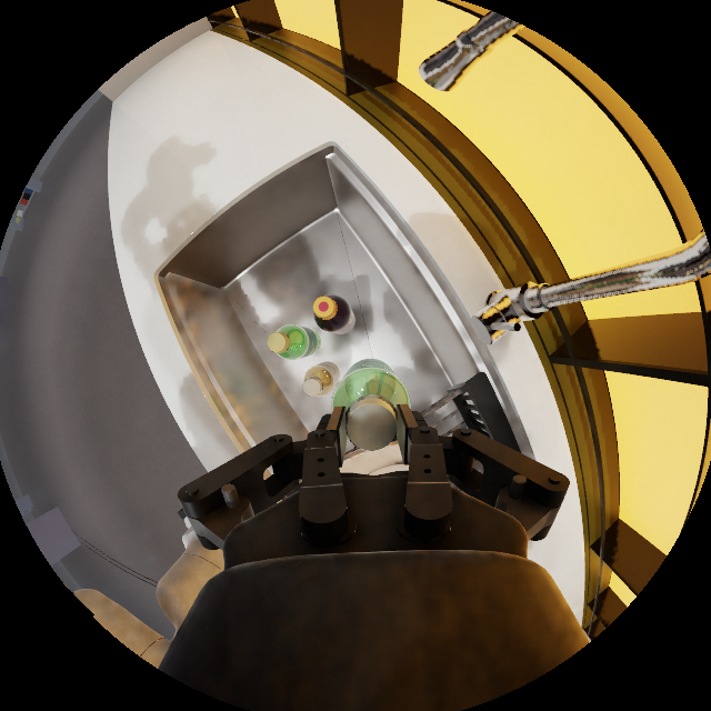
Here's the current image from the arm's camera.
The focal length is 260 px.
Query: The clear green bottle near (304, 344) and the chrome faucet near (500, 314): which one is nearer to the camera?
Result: chrome faucet
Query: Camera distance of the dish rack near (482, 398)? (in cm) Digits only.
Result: 36.6
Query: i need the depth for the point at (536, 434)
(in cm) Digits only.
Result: 33.0
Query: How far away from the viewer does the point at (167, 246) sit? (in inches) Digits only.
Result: 13.6
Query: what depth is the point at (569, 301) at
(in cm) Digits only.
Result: 17.3
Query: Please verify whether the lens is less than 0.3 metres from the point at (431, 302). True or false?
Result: False.
